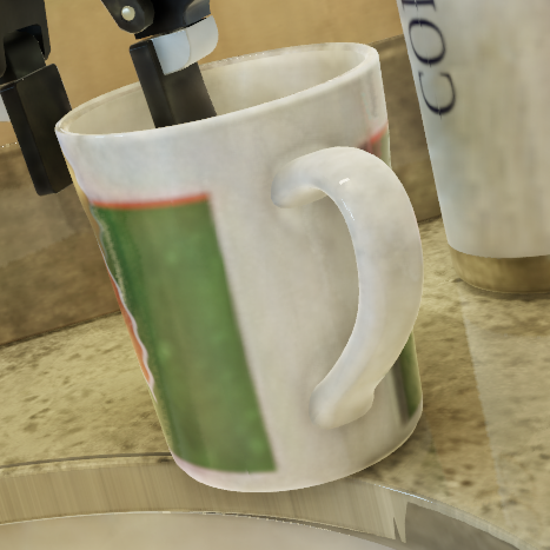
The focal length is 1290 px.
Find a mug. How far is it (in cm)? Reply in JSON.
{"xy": [218, 222], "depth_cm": 32.7}
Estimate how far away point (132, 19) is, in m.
0.355
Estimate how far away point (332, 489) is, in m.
0.359
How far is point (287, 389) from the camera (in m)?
0.341
